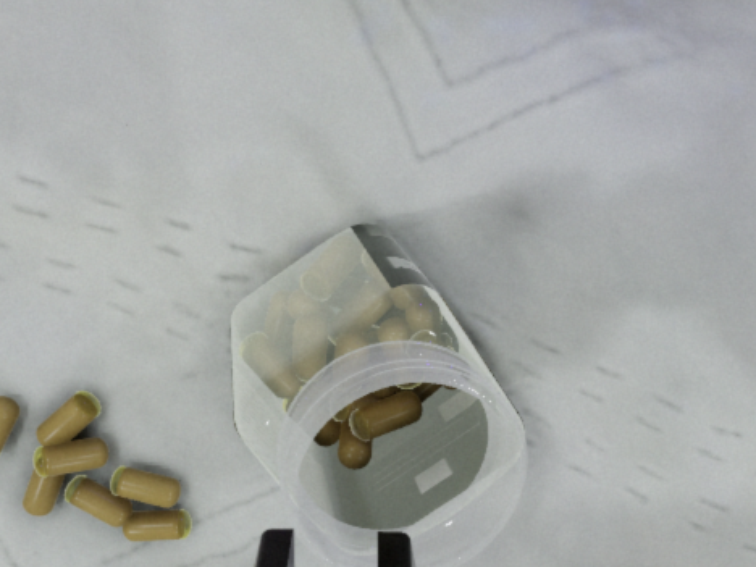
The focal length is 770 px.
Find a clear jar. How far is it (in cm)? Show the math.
Location: (361, 304)
Opposite edges: (274, 481), (476, 348)
Size in pixels = √((476 - 274)² + (481 - 348)²) = 242 px
True size ≈ 6.5 cm
Depth = focal length × true size / size in pixels = 770 × 6.5 / 242 = 20.7 cm
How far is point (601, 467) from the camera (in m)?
0.31
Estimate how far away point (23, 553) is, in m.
0.32
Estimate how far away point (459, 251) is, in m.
0.28
